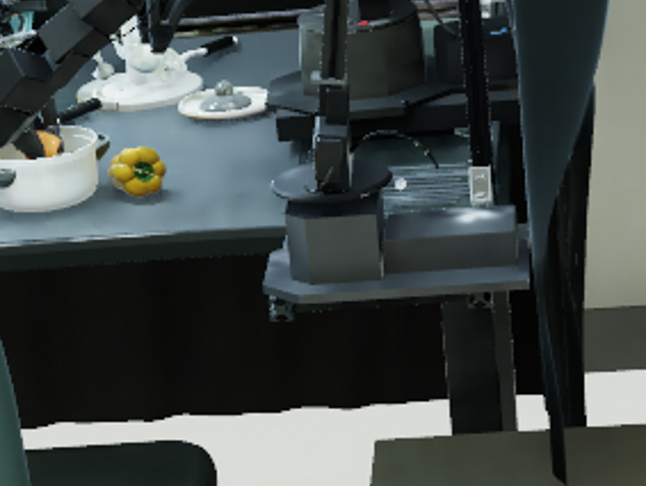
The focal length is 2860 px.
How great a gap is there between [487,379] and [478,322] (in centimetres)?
6.0

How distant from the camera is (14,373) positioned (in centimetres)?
357.9

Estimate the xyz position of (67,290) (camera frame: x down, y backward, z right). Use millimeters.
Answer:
(60, -3546, -318)

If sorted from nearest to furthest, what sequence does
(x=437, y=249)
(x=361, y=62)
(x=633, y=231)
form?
(x=437, y=249)
(x=361, y=62)
(x=633, y=231)

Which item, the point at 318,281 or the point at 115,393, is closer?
the point at 318,281

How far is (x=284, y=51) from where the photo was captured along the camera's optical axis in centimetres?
328.6

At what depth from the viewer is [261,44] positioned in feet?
10.913

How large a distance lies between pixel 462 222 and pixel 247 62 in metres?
0.851

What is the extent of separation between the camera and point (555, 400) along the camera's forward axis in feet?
8.649

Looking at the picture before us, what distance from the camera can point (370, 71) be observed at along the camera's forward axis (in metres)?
2.889

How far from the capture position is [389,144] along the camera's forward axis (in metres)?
2.896

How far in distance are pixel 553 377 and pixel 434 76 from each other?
450 millimetres

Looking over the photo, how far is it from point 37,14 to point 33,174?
69.2 cm

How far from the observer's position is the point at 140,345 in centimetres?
355.7

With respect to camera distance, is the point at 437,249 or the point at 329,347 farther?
the point at 329,347

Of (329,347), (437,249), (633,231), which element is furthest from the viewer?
(633,231)

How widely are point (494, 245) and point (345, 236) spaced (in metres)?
0.126

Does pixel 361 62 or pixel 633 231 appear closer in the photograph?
pixel 361 62

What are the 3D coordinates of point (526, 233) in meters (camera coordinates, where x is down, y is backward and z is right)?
(-0.008, -2.502, 0.177)

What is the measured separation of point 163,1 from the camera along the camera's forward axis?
2.877 meters

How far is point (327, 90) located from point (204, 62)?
2.852 ft

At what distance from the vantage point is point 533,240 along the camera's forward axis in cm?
260.2

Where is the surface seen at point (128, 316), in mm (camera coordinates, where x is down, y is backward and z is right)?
(91, -3548, -241)
